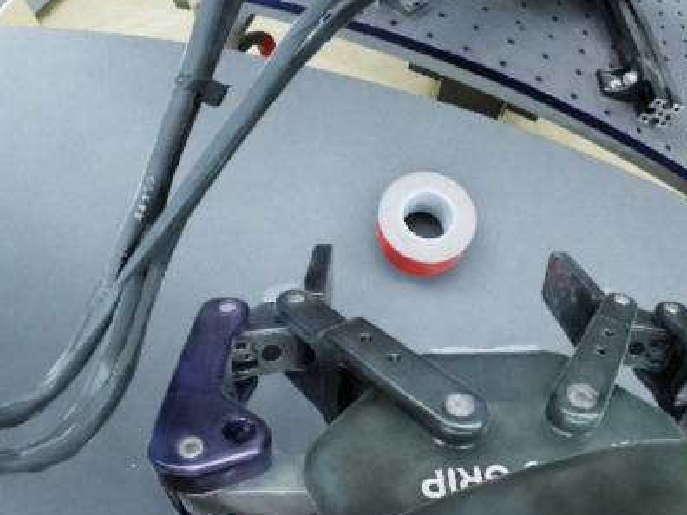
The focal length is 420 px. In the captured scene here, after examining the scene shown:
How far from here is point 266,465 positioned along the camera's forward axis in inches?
2.82

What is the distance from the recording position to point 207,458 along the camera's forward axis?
66mm

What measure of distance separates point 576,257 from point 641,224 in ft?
0.206

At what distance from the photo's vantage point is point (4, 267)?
23.7cm

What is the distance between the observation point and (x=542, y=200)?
0.240m

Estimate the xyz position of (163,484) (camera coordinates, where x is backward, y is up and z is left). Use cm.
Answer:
(-6.6, -4.2, 3.4)

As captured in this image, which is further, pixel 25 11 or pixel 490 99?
pixel 25 11

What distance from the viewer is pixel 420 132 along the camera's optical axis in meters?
0.257

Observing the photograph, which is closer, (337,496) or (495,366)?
(337,496)

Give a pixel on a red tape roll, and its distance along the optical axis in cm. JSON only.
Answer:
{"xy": [453, 215], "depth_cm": 21.1}

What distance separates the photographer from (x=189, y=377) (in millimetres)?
85

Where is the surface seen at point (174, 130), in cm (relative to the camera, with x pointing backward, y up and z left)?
(-7.7, 2.5, 3.4)

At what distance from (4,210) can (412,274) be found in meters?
0.306

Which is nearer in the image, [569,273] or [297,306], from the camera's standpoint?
[297,306]

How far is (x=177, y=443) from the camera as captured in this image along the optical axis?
0.068 m

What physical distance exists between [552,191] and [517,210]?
30mm

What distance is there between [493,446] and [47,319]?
269mm

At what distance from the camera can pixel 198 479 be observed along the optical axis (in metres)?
0.065
